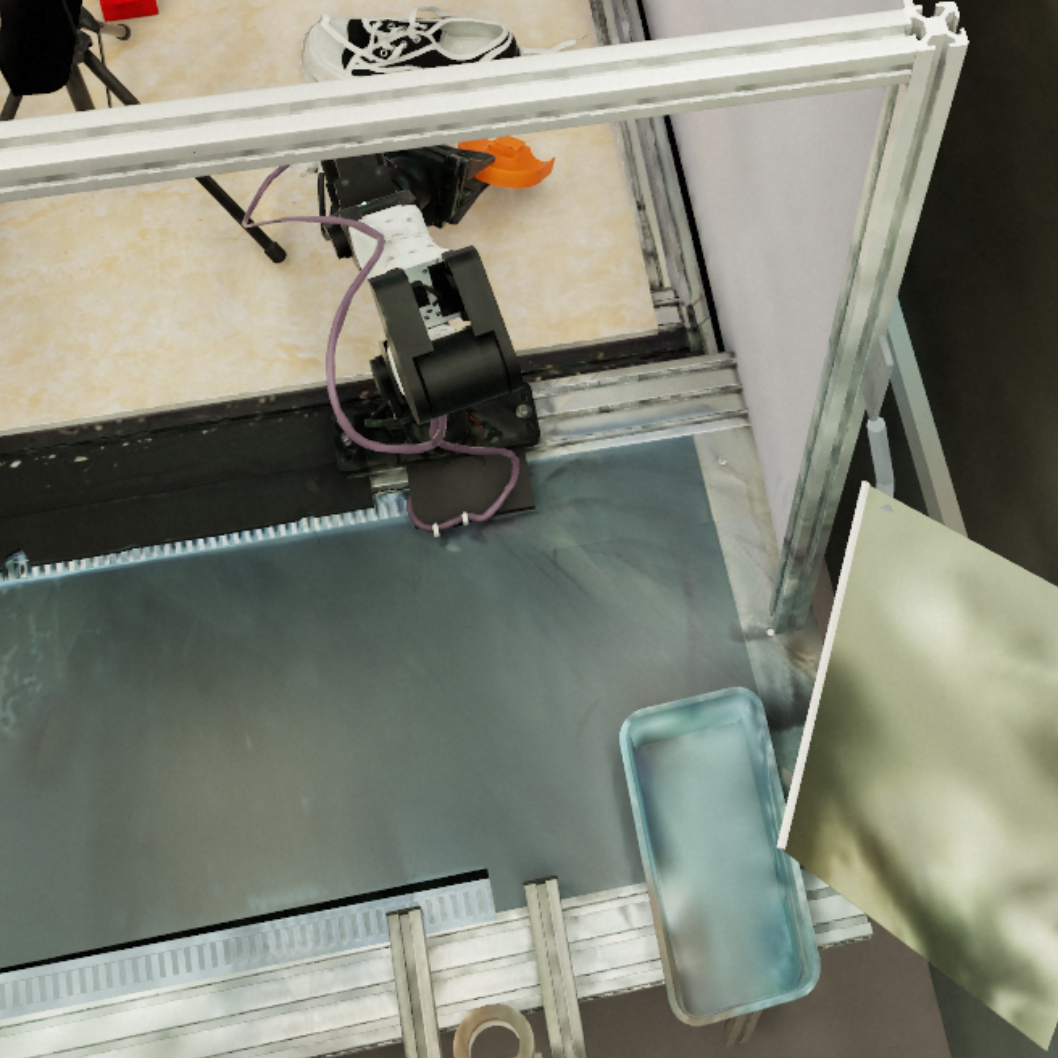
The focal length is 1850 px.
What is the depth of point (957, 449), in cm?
187.0
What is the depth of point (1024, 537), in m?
1.689
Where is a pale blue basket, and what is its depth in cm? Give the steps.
Position in the image: (691, 794)
Edge pixels: (681, 700), (751, 1012)
Size in the image = sqrt((751 - 681)**2 + (1012 - 700)**2) = 320 px
True size ~ 28.1 cm
Depth = focal length * true size / size in the image = 1850 * 28.1 / 320 = 162.5 cm
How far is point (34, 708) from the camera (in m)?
1.714
